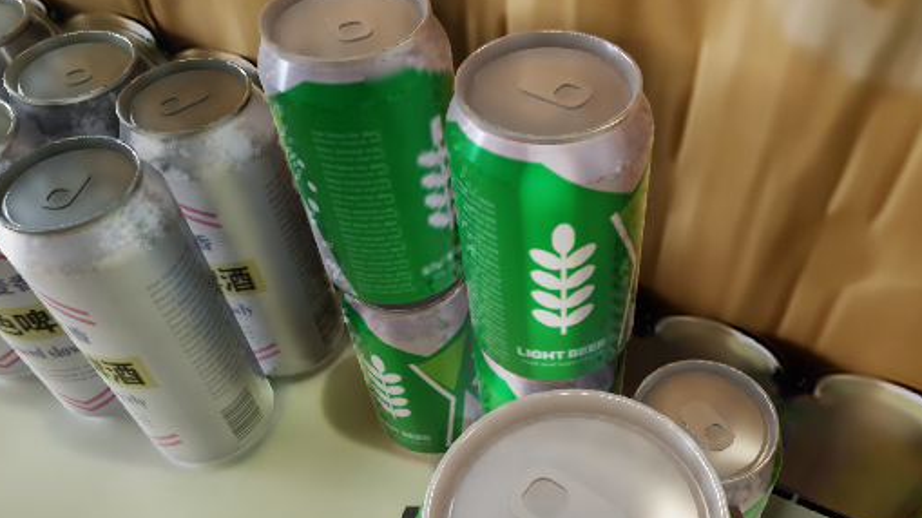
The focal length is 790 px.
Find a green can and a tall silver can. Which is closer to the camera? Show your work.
Green can: pixel (558, 100), depth ≈ 22.3 cm
Tall silver can: pixel (75, 218), depth ≈ 28.5 cm
Compare the depths: 22.3 < 28.5
Closer: green can
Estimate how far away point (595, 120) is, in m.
0.219
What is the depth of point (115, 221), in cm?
28.7
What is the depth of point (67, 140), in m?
0.308
